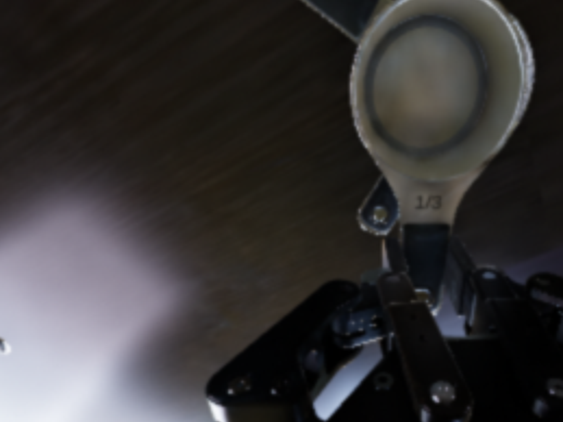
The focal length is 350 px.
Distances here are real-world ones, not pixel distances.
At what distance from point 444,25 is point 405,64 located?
0.068 feet

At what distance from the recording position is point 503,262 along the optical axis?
279 mm

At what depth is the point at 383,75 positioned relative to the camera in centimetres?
15.7

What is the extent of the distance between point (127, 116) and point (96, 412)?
0.386 m

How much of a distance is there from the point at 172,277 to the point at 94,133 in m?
0.128

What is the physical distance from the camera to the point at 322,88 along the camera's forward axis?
0.868 feet

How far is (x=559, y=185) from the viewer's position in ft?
0.797

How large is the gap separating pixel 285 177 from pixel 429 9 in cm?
17.2

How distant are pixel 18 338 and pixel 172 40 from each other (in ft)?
1.164

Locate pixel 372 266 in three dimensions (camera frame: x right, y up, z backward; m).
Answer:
(0.088, -0.053, -0.313)

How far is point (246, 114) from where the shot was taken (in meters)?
0.285

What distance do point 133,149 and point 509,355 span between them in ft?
0.987

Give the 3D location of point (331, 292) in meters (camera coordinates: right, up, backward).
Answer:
(0.018, -0.028, -0.113)

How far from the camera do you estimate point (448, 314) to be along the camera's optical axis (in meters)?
0.316

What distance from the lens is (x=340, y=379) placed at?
0.385 meters

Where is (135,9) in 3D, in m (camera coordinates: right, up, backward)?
(-0.076, 0.115, -0.277)

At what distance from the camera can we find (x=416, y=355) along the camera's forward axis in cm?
7.2

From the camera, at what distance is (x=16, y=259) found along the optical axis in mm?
390
